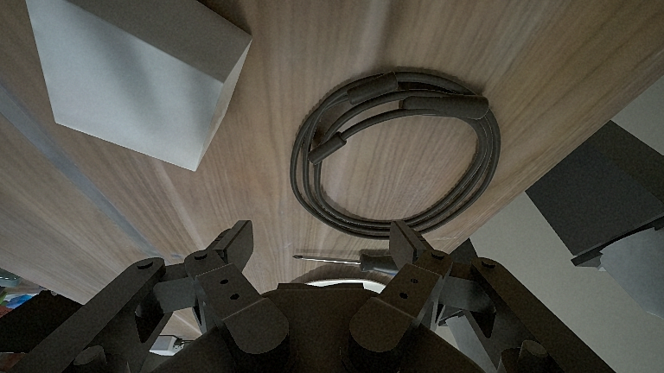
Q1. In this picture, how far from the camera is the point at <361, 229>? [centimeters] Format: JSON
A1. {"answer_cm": 30.8}

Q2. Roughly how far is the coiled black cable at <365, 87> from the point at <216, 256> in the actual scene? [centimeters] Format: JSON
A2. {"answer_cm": 13.7}

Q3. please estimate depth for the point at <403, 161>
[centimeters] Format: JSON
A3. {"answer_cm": 22.8}

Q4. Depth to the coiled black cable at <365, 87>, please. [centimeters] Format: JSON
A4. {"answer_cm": 16.0}

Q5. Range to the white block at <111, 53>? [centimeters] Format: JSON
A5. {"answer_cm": 9.2}

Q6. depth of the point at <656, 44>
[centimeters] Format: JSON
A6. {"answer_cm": 15.4}

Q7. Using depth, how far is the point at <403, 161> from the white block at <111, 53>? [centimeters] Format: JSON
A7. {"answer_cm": 21.0}

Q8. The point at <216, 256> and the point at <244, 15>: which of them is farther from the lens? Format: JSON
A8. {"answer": "point at <244, 15>"}

